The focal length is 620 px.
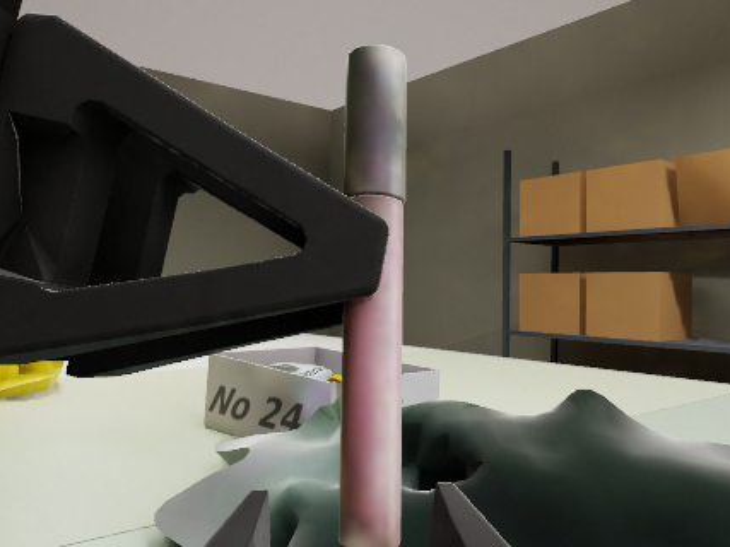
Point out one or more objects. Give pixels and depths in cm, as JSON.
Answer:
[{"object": "pink marker", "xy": [376, 522], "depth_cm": 11.5}]

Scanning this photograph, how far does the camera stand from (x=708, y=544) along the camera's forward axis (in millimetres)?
454

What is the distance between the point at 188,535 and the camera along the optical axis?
59.4 centimetres

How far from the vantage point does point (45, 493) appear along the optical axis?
2.533ft

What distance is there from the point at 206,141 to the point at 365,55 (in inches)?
1.47

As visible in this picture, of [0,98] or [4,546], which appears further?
[4,546]

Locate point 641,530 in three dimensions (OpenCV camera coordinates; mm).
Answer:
(205, 191, 465)

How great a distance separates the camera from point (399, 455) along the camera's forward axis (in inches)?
4.73

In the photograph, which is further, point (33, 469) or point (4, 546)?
point (33, 469)

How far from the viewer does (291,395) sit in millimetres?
984

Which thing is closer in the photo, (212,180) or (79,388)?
(212,180)

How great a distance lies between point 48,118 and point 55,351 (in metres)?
0.043

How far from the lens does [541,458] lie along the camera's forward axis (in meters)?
0.510

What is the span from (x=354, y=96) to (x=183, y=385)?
1.605 m

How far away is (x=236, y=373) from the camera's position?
3.566 feet

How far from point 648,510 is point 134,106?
480 mm

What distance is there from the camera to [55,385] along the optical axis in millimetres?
1590

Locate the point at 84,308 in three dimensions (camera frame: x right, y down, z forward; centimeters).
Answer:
(-5.1, 0.6, 11.2)
